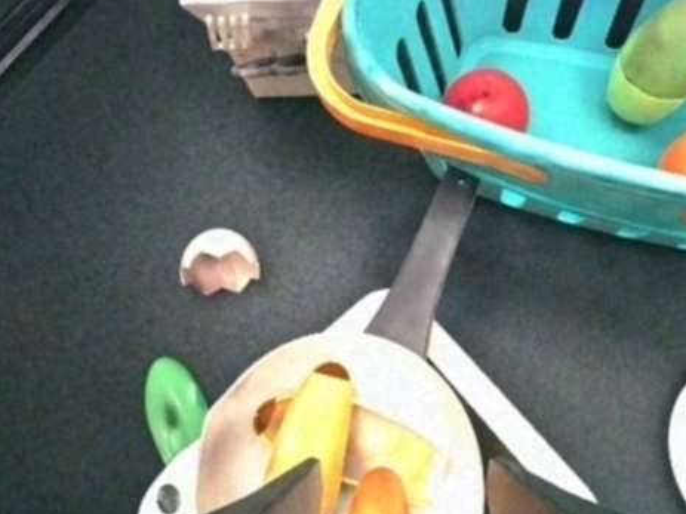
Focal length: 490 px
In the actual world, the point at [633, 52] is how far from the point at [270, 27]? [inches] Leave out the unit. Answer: 7.7
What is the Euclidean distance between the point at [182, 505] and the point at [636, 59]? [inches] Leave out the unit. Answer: 12.5
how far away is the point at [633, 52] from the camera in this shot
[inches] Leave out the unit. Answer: 9.7
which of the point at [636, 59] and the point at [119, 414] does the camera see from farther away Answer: point at [119, 414]
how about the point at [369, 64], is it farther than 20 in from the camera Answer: no
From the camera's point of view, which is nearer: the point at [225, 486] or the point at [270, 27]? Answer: point at [225, 486]
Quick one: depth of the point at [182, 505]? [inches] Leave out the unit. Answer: 9.5
